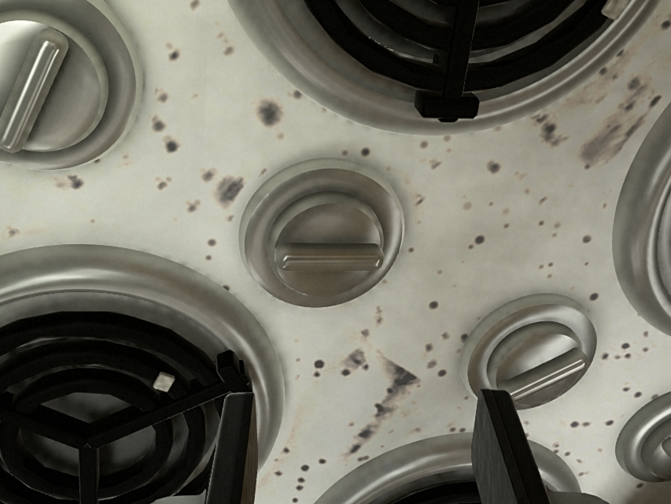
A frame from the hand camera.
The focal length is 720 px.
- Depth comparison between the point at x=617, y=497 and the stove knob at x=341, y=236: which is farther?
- the point at x=617, y=497
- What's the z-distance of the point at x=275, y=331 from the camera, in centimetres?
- 24.4 centimetres
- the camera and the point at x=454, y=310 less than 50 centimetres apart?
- yes
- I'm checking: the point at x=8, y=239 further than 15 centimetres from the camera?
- yes
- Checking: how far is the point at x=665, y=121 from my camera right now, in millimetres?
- 226 millimetres
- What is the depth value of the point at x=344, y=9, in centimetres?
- 18.9 centimetres
